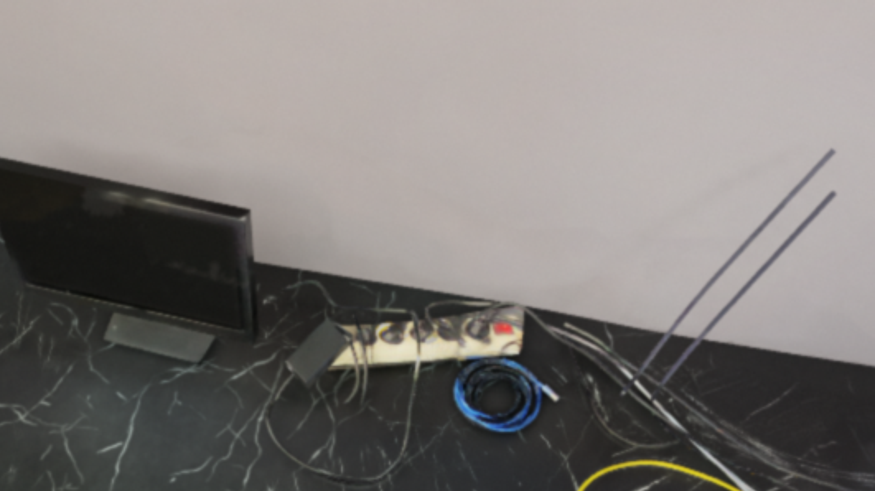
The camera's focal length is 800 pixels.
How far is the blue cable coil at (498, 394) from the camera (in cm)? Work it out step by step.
Physical size ≈ 12.4 cm
Endpoints: (469, 365), (528, 424)
Size in the image = √((528 − 469)² + (424 − 365)²) = 83 px
Depth = focal length × physical size / size in the image = 800 × 12.4 / 83 = 119.5 cm
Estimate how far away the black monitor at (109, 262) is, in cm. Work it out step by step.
Physical size ≈ 37.7 cm
Endpoints: (3, 240), (255, 293)
Size in the image = √((255 − 3)² + (293 − 240)²) = 258 px
Depth = focal length × physical size / size in the image = 800 × 37.7 / 258 = 116.9 cm
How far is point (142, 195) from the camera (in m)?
1.016
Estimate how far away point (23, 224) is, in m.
1.102
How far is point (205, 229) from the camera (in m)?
1.022
